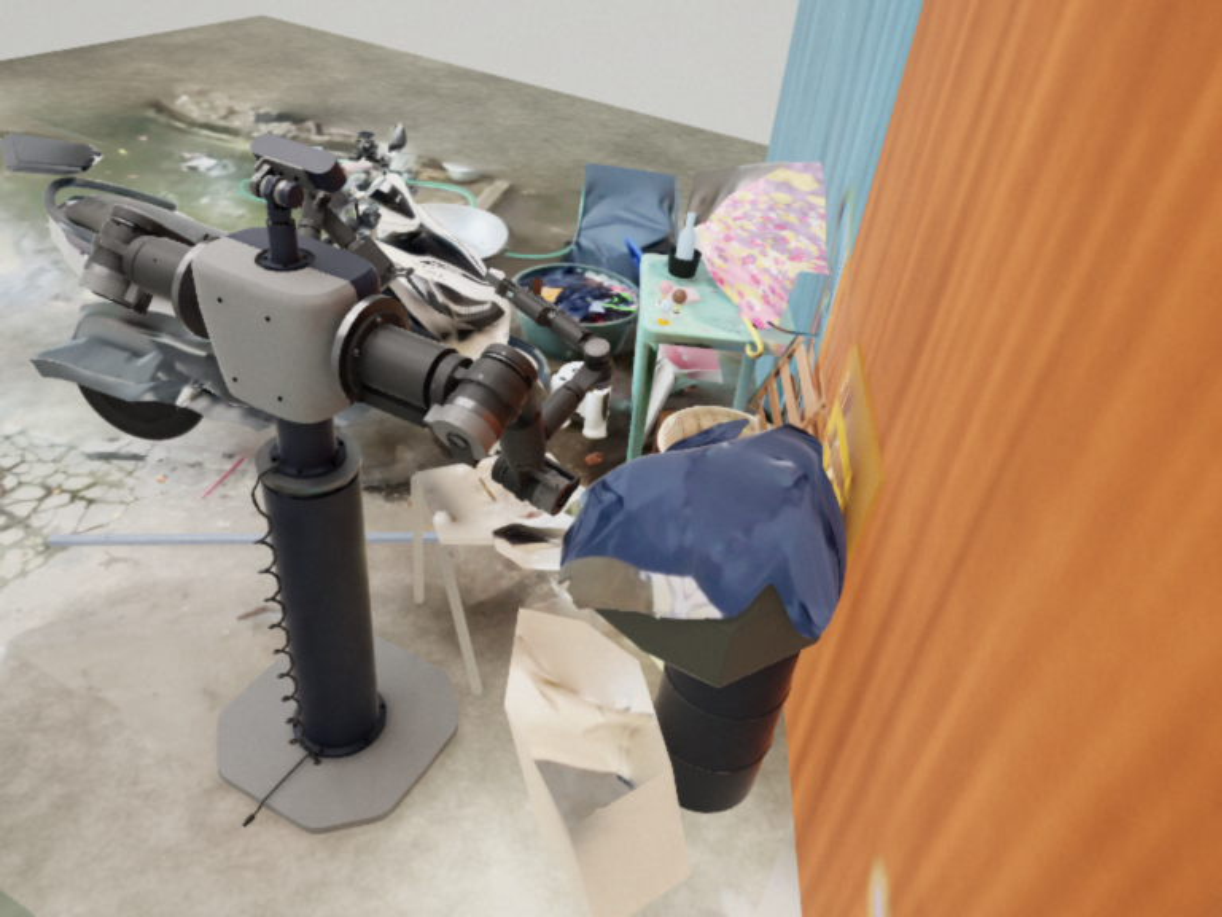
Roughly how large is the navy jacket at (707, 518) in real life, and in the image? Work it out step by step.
Real span: about 52.6 cm
Endpoints: (581, 503), (844, 536)
Span in the image = sqrt((844 - 581)^2 + (536 - 503)^2) = 265 px
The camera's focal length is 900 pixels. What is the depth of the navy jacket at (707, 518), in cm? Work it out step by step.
Depth = focal length * real span / span in the image = 900 * 52.6 / 265 = 178.6 cm
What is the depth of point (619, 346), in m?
3.681
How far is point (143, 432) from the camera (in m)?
2.886
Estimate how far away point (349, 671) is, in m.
1.908
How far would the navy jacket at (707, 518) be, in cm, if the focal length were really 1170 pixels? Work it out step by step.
Depth = focal length * real span / span in the image = 1170 * 52.6 / 265 = 232.2 cm
